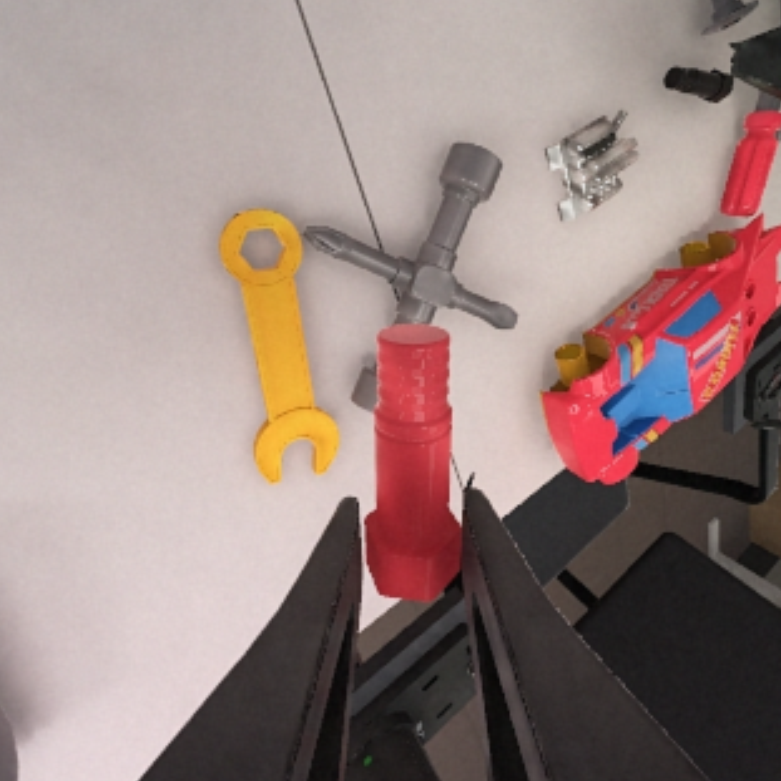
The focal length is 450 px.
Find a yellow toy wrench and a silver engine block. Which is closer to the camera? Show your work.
Yellow toy wrench: at (292, 390), depth ≈ 22.1 cm
Silver engine block: at (583, 182), depth ≈ 27.1 cm
Depths: 22.1 < 27.1
Answer: yellow toy wrench
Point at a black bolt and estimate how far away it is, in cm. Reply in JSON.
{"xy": [709, 84], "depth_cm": 30.9}
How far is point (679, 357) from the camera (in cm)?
30.1
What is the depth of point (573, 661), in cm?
5.6
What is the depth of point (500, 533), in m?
0.08
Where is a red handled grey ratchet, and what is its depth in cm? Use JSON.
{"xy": [749, 166], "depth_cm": 35.4}
